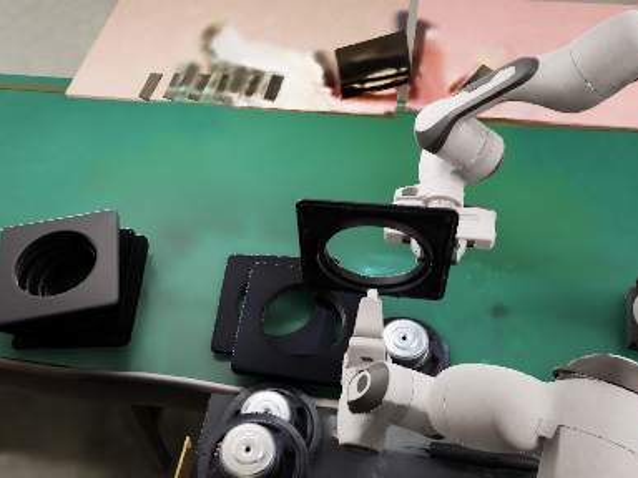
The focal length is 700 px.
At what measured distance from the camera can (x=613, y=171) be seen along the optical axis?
1873mm

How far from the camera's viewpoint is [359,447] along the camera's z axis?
1.17 metres

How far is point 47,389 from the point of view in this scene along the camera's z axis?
62.50 inches

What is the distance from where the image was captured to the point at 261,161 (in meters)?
1.95

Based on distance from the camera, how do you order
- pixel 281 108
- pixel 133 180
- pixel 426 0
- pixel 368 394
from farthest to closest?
pixel 426 0 > pixel 281 108 > pixel 133 180 > pixel 368 394

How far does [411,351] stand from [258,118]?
3.027 feet

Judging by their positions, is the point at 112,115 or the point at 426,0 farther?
the point at 426,0

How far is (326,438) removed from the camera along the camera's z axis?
1.42 meters

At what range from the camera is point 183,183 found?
190.4cm

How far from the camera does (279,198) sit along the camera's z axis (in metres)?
1.86

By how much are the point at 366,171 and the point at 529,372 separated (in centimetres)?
69.0

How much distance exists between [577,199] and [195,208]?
98.8 centimetres

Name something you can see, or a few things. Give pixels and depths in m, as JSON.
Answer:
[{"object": "glossy dark box", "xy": [376, 67], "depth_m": 2.067}]

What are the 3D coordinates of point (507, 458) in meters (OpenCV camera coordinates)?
(0.352, 0.411, 1.322)

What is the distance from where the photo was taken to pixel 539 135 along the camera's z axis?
6.468ft

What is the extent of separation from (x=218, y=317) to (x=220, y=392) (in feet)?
0.60

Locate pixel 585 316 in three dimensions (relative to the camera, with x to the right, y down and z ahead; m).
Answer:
(0.598, 0.173, 1.596)

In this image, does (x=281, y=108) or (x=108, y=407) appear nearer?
(x=281, y=108)
